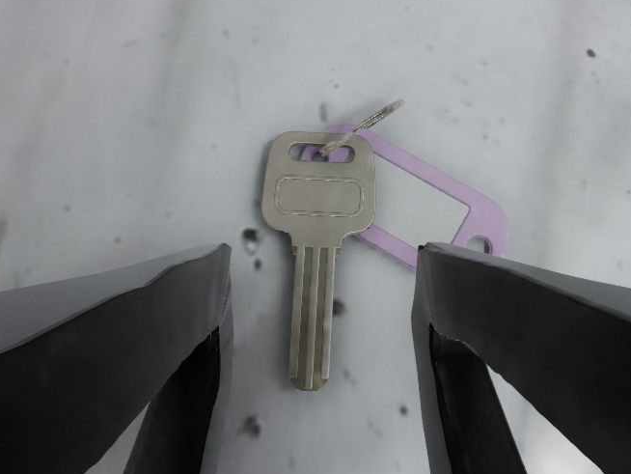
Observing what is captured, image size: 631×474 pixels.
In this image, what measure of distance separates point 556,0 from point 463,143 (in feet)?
0.136

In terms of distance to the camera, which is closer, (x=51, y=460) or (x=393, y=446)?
(x=51, y=460)

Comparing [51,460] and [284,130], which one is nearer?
[51,460]

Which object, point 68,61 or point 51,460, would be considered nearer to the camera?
point 51,460

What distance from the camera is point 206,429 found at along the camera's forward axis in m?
0.070

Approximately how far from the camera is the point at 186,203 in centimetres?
13.1

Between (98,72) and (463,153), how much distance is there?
0.278 ft

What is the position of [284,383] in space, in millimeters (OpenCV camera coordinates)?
(-7, 31, 125)

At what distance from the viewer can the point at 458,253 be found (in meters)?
0.072

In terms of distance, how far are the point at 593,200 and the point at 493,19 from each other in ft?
0.155

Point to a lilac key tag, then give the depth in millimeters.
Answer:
(315, 199), 127 millimeters

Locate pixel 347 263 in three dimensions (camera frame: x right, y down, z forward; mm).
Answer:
(7, 6, 130)

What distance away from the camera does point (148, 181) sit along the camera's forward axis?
13.2 cm

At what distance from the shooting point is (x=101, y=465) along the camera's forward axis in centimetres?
12.2

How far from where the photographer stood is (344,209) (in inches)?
4.97

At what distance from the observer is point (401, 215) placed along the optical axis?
0.423 ft

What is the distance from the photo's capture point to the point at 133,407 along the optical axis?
44 mm

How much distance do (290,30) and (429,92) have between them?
0.035 metres
